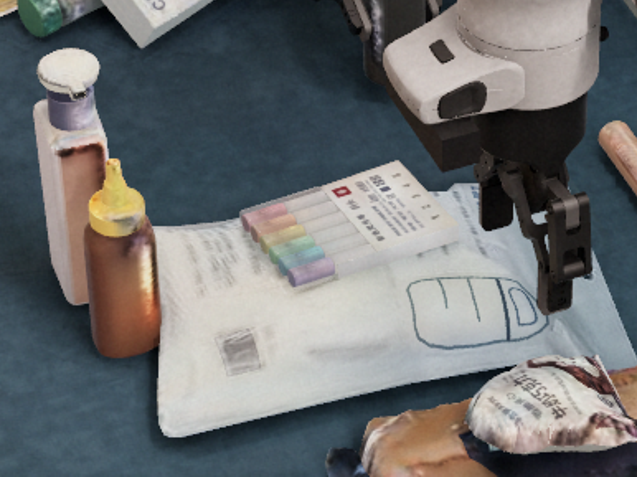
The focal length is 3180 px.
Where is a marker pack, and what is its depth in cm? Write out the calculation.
Pixel: (339, 236)
Edges: (264, 252), (433, 198)
Size in the image = sqrt((433 - 264)**2 + (252 - 198)**2) = 177 px
Physical size ~ 13.8 cm
Depth = focal length * physical size / size in the image = 3180 * 13.8 / 177 = 247.9 cm
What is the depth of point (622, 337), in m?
2.292
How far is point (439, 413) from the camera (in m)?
2.204
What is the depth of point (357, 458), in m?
2.193
